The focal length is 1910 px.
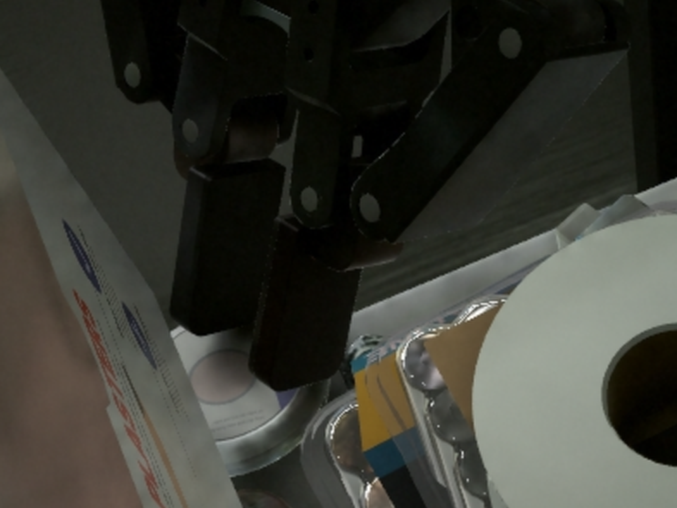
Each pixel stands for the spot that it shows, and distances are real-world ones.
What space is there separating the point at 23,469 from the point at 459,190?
11.1cm

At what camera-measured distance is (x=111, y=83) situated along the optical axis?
2239mm

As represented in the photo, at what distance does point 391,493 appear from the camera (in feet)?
1.120

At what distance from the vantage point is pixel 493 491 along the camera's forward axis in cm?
28.9

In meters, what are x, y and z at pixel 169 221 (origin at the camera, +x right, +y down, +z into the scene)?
(-0.187, -0.036, 2.124)

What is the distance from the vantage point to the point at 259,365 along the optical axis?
1.264 feet

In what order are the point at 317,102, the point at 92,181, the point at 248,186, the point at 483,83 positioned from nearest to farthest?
the point at 483,83
the point at 317,102
the point at 248,186
the point at 92,181

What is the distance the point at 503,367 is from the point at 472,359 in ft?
0.081

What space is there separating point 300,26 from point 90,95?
1908 millimetres

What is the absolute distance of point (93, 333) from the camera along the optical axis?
281mm

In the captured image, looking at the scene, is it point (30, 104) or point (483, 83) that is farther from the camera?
point (30, 104)

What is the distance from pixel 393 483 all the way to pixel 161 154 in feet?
6.068

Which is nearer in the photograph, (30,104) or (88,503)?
(88,503)

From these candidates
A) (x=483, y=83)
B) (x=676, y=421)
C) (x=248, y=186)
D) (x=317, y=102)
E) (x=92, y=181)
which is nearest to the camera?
(x=676, y=421)

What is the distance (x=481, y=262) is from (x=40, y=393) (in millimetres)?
170

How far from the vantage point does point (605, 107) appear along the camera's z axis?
6.872ft

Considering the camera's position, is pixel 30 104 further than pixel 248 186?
Yes

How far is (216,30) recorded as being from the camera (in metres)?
0.371

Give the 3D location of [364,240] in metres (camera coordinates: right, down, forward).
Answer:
(0.005, -0.003, 0.367)

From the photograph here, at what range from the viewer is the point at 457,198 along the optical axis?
13.74 inches

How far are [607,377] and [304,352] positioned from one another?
0.123 meters

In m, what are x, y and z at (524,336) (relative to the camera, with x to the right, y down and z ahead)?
(0.027, 0.012, 0.278)

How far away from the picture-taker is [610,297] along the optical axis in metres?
0.279
